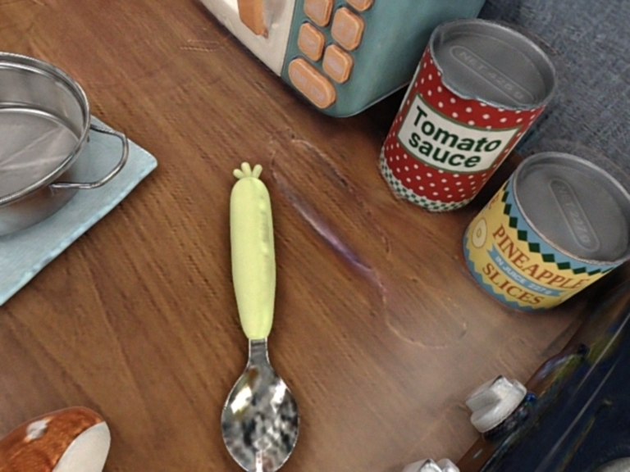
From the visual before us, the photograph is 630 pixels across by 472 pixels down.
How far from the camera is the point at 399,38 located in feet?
0.799

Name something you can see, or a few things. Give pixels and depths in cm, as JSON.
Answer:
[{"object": "spoon", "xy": [267, 424], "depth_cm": 19.5}]

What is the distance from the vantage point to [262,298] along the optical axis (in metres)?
0.214

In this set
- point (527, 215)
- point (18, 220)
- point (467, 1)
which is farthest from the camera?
point (467, 1)

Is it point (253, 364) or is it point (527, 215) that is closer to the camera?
point (253, 364)

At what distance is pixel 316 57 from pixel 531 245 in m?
0.156

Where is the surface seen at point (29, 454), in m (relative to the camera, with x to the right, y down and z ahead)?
(-0.087, 0.067, 0.143)

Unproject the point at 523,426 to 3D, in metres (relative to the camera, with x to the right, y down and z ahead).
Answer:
(0.081, 0.074, 0.183)

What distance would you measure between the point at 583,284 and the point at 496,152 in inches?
3.04

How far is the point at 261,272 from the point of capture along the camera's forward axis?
0.220 meters

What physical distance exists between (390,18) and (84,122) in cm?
15.5

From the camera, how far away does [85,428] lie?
15.6 centimetres

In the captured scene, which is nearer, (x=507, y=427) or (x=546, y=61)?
(x=507, y=427)

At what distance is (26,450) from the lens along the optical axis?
0.473 ft

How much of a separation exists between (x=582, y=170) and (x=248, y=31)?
220mm

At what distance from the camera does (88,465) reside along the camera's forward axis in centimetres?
15.3

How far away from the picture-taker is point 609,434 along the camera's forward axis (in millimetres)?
183

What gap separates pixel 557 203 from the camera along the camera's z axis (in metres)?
0.234
